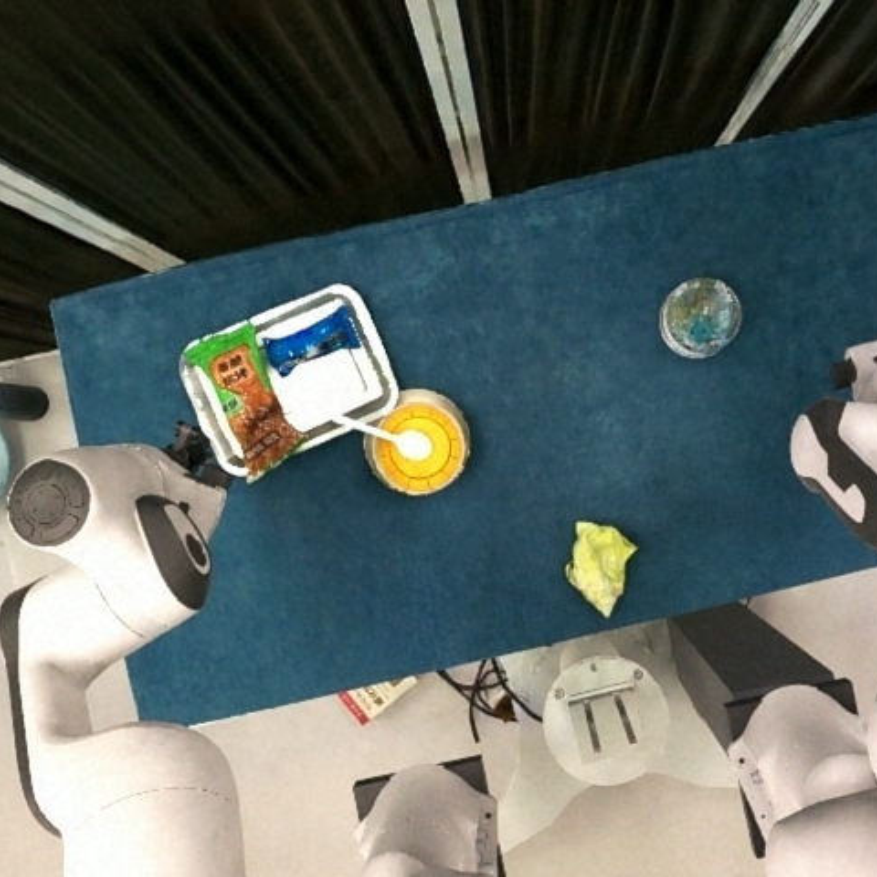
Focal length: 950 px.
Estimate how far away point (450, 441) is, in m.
1.223
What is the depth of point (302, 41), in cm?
98.3
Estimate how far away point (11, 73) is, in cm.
85.4
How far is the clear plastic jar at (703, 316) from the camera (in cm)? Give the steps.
True size ≈ 10.1 cm
Opposite edges: (661, 316), (741, 316)
Apparent size = 741 - 661 = 80 px
Distance from the camera = focal length * true size / apparent size = 950 * 10.1 / 80 = 119.9 cm
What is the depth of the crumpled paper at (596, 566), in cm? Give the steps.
True size ≈ 10.1 cm
Opposite edges: (586, 598), (610, 526)
Apparent size = sqrt((610 - 586)^2 + (598 - 526)^2) = 76 px
Distance from the camera = focal length * true size / apparent size = 950 * 10.1 / 76 = 126.2 cm
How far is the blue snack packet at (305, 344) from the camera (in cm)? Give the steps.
True size ≈ 11.7 cm
Opposite edges: (268, 360), (352, 326)
Apparent size = sqrt((352 - 268)^2 + (360 - 326)^2) = 91 px
Distance from the camera = focal length * true size / apparent size = 950 * 11.7 / 91 = 122.1 cm
